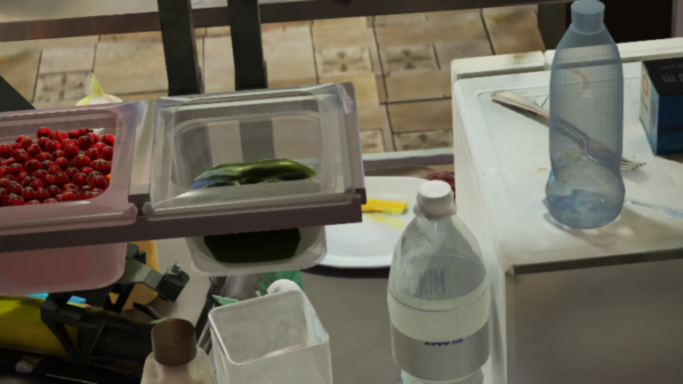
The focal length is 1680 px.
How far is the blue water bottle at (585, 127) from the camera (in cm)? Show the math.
Actual size: about 6.3 cm
Opposite edges: (548, 127), (623, 127)
Apparent size = 623 - 548 = 75 px
Depth = focal length * actual size / apparent size = 1680 * 6.3 / 75 = 141.1 cm
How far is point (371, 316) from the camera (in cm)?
189.0
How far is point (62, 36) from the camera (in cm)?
277.1
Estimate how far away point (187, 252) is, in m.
2.027
